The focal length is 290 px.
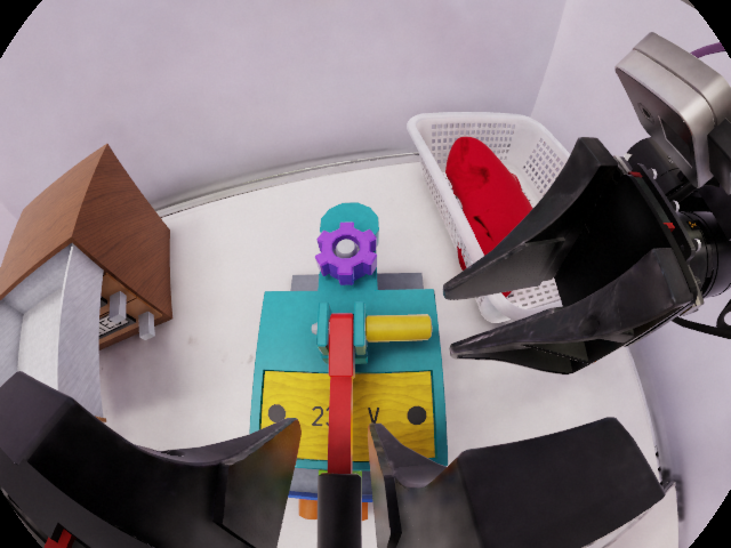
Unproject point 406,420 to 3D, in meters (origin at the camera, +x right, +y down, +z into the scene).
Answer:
(0.027, 0.096, 0.174)

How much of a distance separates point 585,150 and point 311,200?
0.412m

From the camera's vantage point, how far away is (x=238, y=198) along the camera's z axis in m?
0.469

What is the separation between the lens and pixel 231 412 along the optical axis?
0.298m

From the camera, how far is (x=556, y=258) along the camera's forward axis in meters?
0.147

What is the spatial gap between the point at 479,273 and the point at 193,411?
0.358 metres

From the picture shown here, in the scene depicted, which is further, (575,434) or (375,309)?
(375,309)

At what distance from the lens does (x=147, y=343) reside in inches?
13.32

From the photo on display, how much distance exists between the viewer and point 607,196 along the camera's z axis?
11.7 centimetres

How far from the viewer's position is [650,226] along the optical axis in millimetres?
73

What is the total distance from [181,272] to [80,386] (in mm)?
274

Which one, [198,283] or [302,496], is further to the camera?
[198,283]

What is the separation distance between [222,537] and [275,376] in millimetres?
148

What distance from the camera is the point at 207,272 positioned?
39.5 cm

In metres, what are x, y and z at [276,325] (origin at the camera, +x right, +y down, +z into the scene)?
(-0.066, 0.039, 0.208)

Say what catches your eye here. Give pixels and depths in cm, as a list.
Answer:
- pin [388, 325]: 16.9 cm
- long lever [331, 509]: 10.7 cm
- star knob [363, 266]: 21.4 cm
- white basket [529, 142]: 44.0 cm

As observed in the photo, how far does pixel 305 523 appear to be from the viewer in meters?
0.234

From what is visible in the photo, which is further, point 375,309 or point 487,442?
point 487,442
